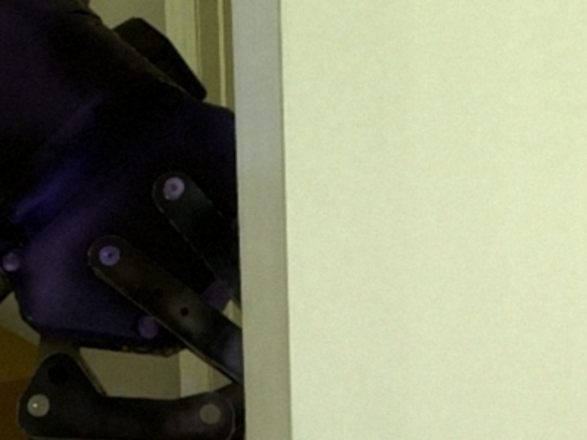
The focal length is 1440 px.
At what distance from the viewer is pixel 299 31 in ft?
0.853

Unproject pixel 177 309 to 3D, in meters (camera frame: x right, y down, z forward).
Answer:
(-0.032, 0.024, 0.393)

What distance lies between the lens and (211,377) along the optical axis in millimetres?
2110

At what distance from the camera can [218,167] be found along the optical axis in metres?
0.410

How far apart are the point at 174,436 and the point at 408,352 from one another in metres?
0.127

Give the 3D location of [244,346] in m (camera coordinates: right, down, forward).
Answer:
(-0.010, 0.027, 0.303)

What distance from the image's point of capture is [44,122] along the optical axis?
0.391m

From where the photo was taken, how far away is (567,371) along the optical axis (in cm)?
28.7

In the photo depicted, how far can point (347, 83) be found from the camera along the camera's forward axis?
0.867ft

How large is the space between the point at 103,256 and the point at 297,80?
0.152 meters

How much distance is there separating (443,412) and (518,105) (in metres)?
0.062

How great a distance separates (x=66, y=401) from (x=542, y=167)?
0.170 m

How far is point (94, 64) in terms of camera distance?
0.401 metres

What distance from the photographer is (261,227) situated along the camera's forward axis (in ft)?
0.928

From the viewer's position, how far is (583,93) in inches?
10.89

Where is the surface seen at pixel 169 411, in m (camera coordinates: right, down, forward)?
(-0.033, 0.052, 0.389)
